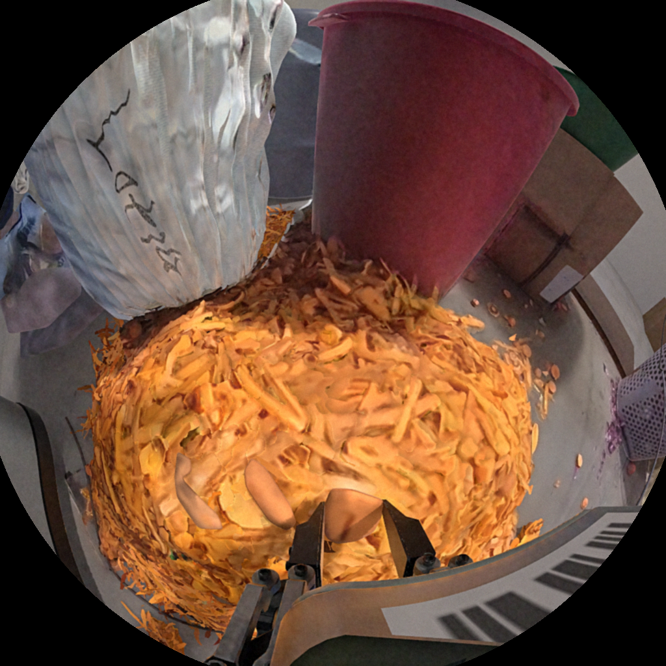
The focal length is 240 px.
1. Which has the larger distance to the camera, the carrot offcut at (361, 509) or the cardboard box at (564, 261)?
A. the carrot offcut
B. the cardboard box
B
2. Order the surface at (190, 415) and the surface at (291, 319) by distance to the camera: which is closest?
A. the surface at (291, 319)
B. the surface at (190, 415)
B
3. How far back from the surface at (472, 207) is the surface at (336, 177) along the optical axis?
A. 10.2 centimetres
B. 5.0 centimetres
B
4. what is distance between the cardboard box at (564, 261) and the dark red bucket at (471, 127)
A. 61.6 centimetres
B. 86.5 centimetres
A
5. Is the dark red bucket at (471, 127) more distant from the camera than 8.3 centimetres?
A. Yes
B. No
A
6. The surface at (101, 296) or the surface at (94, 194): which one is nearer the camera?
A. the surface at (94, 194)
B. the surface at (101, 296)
A
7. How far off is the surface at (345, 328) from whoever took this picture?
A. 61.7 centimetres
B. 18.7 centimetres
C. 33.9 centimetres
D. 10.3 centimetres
C
